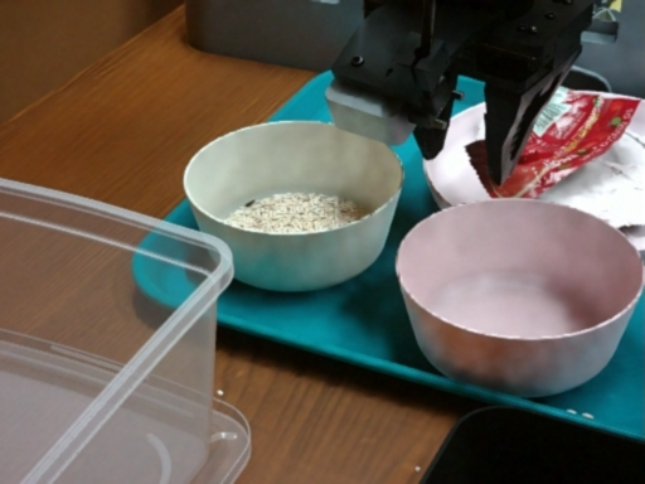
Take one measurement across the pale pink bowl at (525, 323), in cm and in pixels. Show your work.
Actual size ~ 11.6 cm
Edge pixels: (395, 261), (627, 324)
Size in pixels = sqrt((627 - 395)**2 + (324 - 261)**2) = 240 px
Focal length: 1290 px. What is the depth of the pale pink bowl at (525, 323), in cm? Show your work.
Depth = focal length * actual size / size in pixels = 1290 * 11.6 / 240 = 62.4 cm
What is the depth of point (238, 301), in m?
0.684
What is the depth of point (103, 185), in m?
0.796
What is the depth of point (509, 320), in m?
0.660
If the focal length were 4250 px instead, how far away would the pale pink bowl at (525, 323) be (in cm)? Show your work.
Depth = focal length * actual size / size in pixels = 4250 * 11.6 / 240 = 205.4 cm
